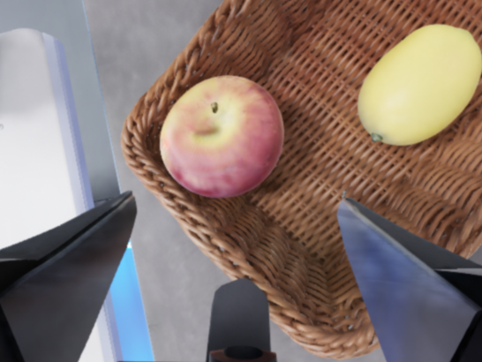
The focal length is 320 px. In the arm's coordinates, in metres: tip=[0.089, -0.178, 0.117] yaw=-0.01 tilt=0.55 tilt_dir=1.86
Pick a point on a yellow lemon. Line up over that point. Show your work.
Yellow lemon: at (425, 86)
Going straight down, the gripper lands at: (259, 201)
Error right in the image ≈ 0.090 m
Error up in the image ≈ 0.065 m
Image right, in the arm's axes = (cos(yaw), sin(yaw)) = (cos(-0.01), sin(-0.01)) = (1.000, -0.010)
Image up, in the arm's axes = (-sin(yaw), cos(yaw)) = (0.010, 1.000)
Move = error right × image right + error up × image up = 0.090 × (1.000, -0.010) + 0.065 × (0.010, 1.000) = (0.091, 0.064) m
New position = tip + move = (0.089, -0.178) + (0.091, 0.064) = (0.180, -0.114) m
Length of the move = √(0.091² + 0.064²) = 0.111 m
Lined up before the move (within 0.02 m)? 0.111 ≥ 0.02, so no
